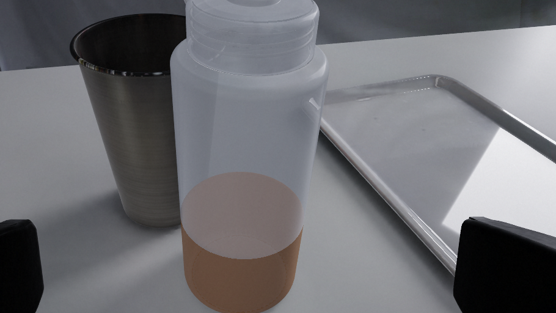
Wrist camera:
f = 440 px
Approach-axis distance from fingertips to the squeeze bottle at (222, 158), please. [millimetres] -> About 81 millimetres.
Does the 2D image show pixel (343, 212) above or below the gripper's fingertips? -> Above.
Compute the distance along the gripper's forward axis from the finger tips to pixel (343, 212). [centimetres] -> About 20.9 centimetres.
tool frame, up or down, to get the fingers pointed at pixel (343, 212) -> Down.
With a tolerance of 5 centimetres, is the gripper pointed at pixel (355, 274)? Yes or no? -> No.
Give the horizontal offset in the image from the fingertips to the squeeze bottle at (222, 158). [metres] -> 0.010 metres to the left.
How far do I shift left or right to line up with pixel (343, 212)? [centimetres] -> 7.1 centimetres to the right.
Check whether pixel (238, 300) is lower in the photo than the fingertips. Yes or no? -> Yes.
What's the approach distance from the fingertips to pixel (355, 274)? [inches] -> About 6.2 inches.
